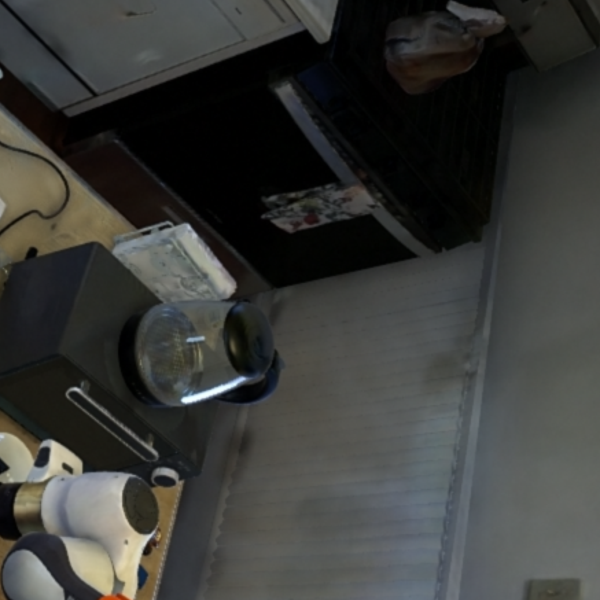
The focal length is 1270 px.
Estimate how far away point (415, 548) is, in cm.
310.0
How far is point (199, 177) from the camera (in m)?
3.393
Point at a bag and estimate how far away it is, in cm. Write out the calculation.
Position in the image: (422, 36)
Endpoints: (387, 64), (510, 21)
Size in pixels = sqrt((510 - 387)^2 + (64 - 21)^2) = 130 px
Actual size: about 29.1 cm
Distance = focal length * actual size / size in pixels = 1270 * 29.1 / 130 = 284.3 cm
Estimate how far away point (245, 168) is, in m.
3.313
